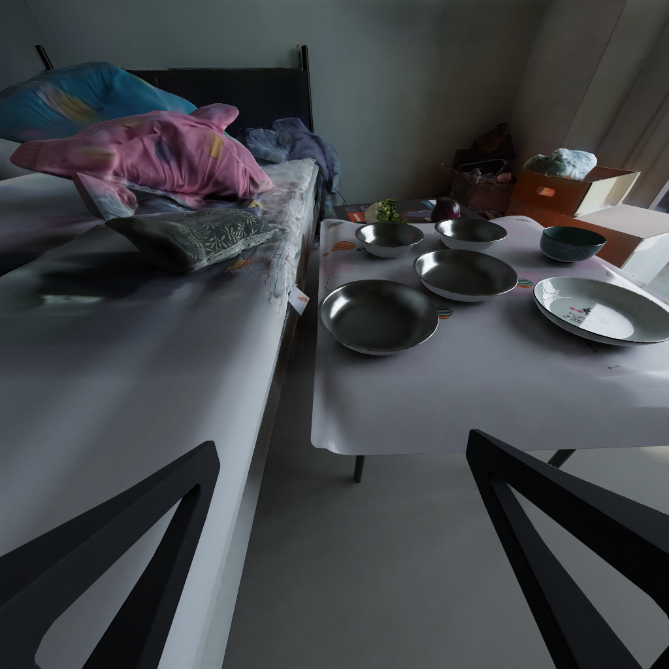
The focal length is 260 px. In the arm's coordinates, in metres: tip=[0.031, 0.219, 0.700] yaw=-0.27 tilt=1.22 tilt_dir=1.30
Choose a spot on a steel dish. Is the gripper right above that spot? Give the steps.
Steel dish: pixel (392, 323)
Where the gripper would land: (344, 595)
Gap right in the image ≈ 0.095 m
Gap up in the image ≈ 0.290 m
Image right, in the arm's axes = (cos(yaw), sin(yaw)) = (cos(-0.27), sin(-0.27)) = (0.964, -0.267)
Image up, in the arm's axes = (-sin(yaw), cos(yaw)) = (0.267, 0.964)
Move = gap right · image right + gap up · image up = 0.095 · (0.964, -0.267) + 0.290 · (0.267, 0.964) = (0.169, 0.254) m
Goal = tip + move = (0.031, 0.219) + (0.169, 0.254) = (0.200, 0.473) m
Distance to move = √(0.169² + 0.254²) = 0.305 m
Lined up (within 0.02 m)? 0.305 ≥ 0.02, so no
